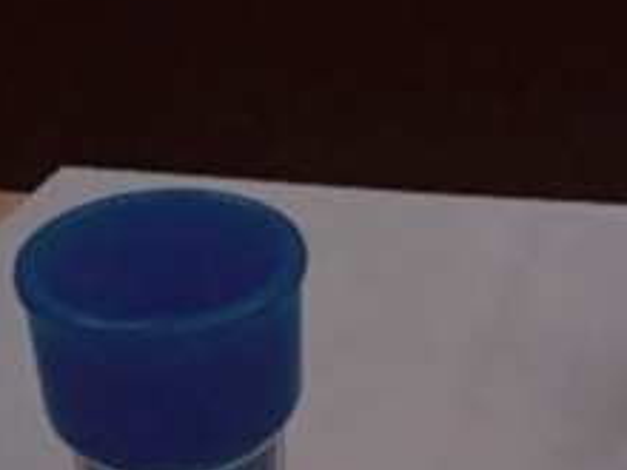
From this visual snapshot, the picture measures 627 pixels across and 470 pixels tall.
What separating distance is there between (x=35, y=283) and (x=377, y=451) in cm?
39.3

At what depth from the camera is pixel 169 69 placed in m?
1.608

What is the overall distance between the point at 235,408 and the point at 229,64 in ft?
5.067

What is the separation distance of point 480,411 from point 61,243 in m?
0.410

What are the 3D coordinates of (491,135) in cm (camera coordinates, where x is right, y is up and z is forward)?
(23.7, 13.2, 148.4)

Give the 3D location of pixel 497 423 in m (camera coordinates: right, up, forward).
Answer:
(0.075, -0.077, 0.453)

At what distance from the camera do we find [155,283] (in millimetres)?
72

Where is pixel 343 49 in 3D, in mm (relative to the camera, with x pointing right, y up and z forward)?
(41, 245, 1498)

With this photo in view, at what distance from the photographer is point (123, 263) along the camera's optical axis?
7.0cm

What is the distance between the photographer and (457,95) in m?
1.471

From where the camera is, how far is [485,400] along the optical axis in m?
0.467

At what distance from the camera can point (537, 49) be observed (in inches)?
55.11

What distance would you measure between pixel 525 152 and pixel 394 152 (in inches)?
7.25

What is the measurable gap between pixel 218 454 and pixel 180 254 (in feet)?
0.049

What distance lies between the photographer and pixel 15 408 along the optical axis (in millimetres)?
487

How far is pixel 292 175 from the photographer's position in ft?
5.383

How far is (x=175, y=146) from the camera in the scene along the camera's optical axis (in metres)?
1.676
